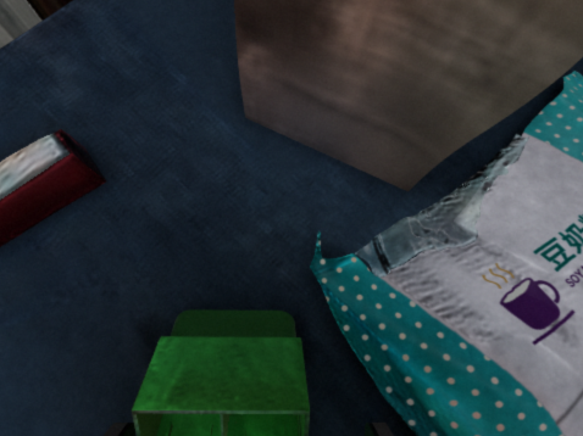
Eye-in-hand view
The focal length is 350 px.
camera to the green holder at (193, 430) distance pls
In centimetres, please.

14.7 centimetres

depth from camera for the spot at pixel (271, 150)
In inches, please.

8.5 inches

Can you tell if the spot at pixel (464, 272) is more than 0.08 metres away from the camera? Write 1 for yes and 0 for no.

1

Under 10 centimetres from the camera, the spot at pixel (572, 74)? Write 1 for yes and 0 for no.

0

